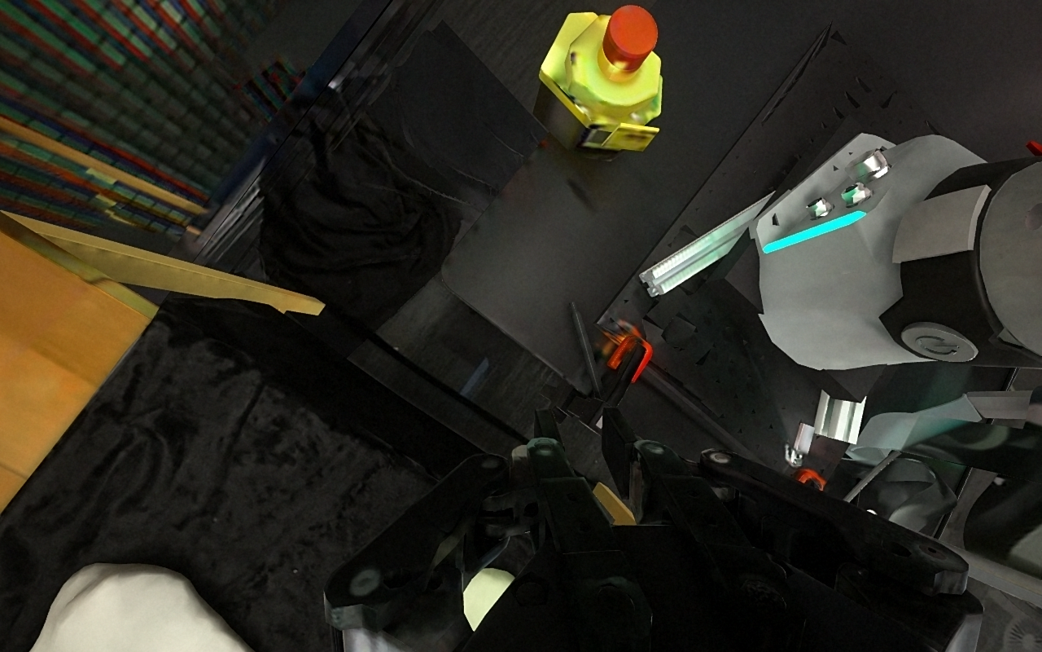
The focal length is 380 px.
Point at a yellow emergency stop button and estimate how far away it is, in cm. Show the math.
Pixel: (594, 66)
Opposite edges: (539, 78), (661, 85)
Size in pixels = √((661 - 539)² + (85 - 78)²) = 122 px
Actual size ≈ 10.2 cm
Depth = focal length × actual size / size in pixels = 380 × 10.2 / 122 = 31.8 cm
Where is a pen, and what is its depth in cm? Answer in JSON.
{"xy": [589, 356], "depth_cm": 36.1}
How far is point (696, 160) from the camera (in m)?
0.402
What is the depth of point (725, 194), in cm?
39.1
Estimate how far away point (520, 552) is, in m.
0.315
